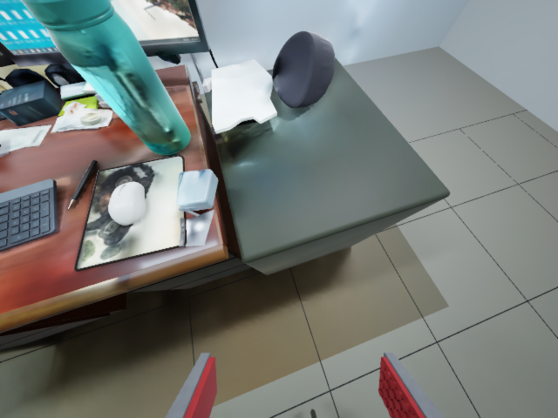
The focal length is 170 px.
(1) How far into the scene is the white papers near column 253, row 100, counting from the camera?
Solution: 51.5 cm
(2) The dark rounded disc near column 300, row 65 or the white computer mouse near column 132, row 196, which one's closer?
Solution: the white computer mouse
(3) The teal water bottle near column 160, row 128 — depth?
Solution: 36.7 cm
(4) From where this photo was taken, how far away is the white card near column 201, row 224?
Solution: 35.4 cm
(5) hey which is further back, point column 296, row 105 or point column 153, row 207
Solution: point column 296, row 105
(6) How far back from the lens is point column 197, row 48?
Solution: 47.4 cm
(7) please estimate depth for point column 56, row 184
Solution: 38.3 cm
